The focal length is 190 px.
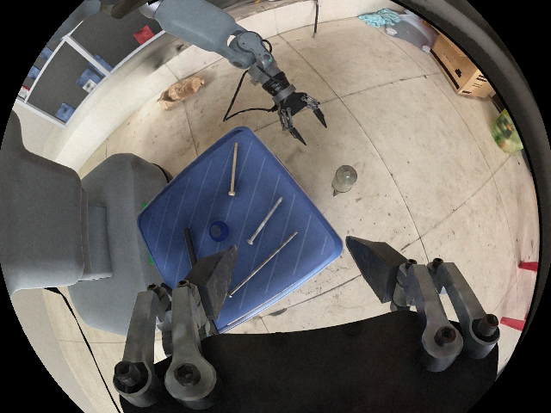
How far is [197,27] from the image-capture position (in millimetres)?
258

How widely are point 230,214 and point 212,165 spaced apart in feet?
0.24

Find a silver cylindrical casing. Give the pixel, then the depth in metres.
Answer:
(345,182), 0.464 metres

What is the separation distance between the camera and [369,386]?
0.02m

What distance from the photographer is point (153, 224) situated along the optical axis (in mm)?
243

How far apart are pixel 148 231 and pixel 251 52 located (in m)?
0.42

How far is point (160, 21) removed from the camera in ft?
0.73

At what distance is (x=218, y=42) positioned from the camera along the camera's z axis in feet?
1.01

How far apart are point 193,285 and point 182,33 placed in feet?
1.60

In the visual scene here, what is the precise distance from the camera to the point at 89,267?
246mm

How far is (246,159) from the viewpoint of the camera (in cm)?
24.2

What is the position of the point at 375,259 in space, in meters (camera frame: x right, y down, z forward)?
(0.049, 0.026, 0.083)

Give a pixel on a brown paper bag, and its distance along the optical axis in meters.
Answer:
(182, 88), 0.674 meters

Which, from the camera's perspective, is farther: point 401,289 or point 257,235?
point 257,235

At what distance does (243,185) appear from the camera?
0.24 meters

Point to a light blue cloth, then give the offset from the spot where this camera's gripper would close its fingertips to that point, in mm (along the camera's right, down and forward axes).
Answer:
(370, 19), offset (561, -1153, 534)

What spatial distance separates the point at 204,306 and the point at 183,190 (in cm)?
20.7

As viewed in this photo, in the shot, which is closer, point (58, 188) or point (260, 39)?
point (58, 188)

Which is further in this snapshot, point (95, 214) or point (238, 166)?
point (95, 214)

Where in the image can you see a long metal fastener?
(295,232)

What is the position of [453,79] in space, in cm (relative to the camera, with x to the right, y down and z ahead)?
(88.6, -63.3, 51.6)
